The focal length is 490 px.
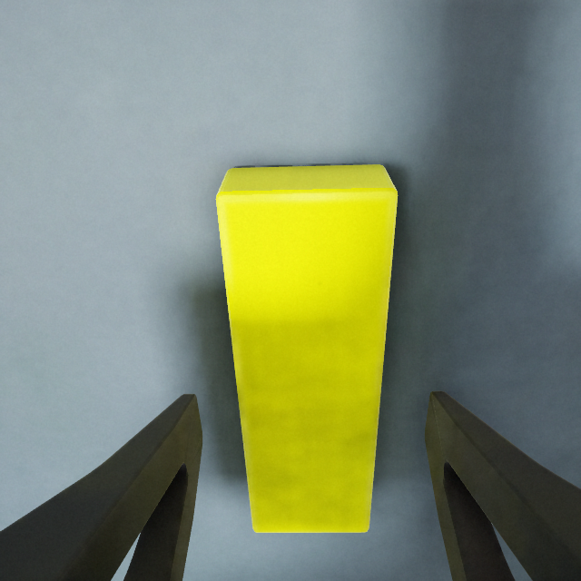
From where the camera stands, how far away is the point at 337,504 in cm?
12.0

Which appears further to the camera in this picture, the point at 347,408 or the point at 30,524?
the point at 347,408

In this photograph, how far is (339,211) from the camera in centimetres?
8.1

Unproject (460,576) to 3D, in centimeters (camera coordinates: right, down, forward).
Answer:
(3.1, 5.2, 8.9)

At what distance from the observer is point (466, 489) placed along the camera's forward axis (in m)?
0.095

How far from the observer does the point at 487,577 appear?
86 mm

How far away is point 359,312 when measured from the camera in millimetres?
91

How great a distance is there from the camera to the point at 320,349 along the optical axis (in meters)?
0.096

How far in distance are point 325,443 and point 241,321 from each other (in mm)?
37

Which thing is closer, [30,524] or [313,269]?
[30,524]

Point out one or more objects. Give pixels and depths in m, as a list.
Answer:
- long yellow block (308, 253): 0.085 m

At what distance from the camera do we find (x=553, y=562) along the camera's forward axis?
5.7cm

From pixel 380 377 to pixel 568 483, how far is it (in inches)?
1.54

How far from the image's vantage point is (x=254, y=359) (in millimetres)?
97

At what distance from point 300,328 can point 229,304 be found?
0.014 metres

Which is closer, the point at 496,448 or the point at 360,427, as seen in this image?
the point at 496,448

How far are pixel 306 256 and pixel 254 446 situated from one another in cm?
4.9

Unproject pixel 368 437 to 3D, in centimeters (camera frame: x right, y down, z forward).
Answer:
(1.7, 3.2, 10.8)
